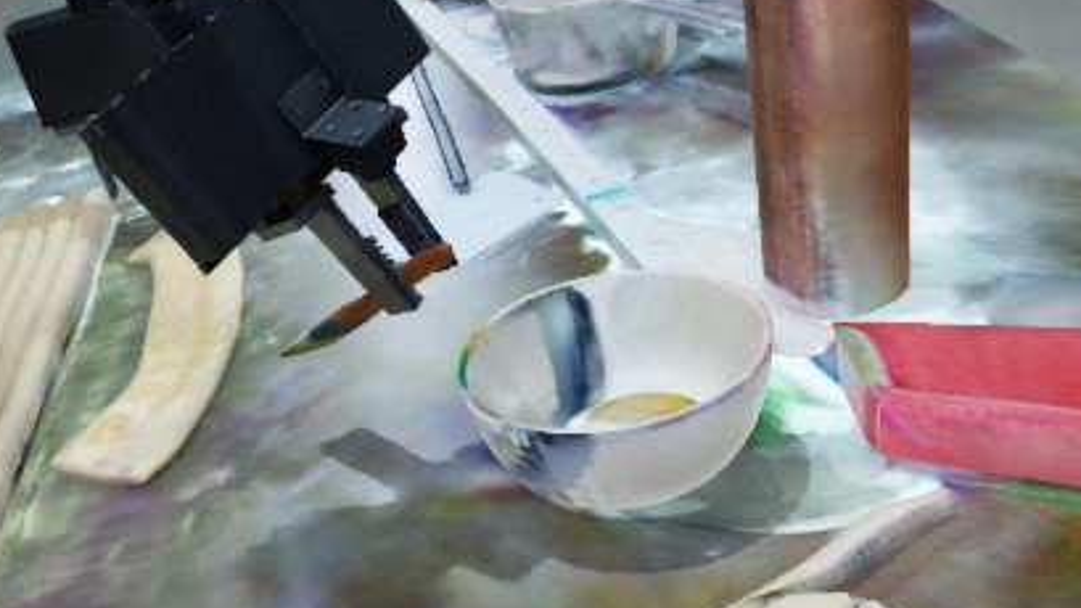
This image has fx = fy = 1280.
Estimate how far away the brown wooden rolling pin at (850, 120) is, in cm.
64.0
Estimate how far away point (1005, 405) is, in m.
0.565
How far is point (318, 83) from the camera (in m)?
0.537
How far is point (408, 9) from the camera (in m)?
1.430
